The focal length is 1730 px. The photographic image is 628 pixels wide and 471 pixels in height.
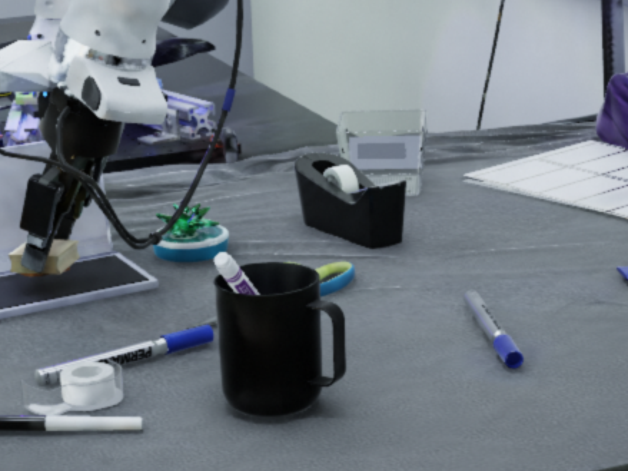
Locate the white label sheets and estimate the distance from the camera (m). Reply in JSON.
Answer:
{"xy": [627, 181], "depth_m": 1.927}

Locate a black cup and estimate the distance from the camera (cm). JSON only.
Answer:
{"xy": [256, 374], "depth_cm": 132.5}

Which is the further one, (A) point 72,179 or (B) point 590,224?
(B) point 590,224

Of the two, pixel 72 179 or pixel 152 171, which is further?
pixel 152 171

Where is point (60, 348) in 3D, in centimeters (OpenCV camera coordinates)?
(-22.1, 9.8, 151.2)

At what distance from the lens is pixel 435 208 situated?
187.3 centimetres

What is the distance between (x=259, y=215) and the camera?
1.874 m

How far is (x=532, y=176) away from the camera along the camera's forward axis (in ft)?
6.429

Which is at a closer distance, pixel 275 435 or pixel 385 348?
pixel 275 435

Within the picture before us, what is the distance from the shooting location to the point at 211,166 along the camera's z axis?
80.58 inches

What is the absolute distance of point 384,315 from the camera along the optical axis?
5.111ft

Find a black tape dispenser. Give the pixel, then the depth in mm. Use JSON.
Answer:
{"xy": [326, 186], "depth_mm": 1785}

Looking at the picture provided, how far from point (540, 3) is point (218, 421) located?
54.61 inches

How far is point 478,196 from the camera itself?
1.909m

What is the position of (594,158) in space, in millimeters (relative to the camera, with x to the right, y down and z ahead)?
(327, -90, 2026)

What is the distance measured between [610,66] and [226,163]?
0.508 m

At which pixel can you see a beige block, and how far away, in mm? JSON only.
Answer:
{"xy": [59, 248], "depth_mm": 1634}

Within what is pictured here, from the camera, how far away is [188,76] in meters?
2.579

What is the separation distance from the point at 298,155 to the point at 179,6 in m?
0.479

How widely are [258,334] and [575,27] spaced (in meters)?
1.298

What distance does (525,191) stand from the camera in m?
1.906
